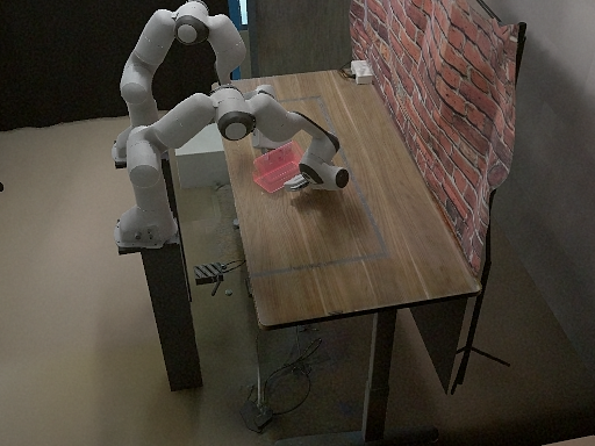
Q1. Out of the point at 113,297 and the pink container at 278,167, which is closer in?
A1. Should be the pink container at 278,167.

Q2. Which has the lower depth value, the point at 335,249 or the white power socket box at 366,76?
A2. The point at 335,249, by the look of it.

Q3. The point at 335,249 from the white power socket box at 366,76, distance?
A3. Roughly 1.10 meters.

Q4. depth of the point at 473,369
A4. 3.23 meters.

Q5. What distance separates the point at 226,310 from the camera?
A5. I'd estimate 3.50 meters.

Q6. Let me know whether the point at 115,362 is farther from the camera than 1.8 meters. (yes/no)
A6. Yes.

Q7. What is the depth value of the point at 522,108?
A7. Depth: 3.47 meters.

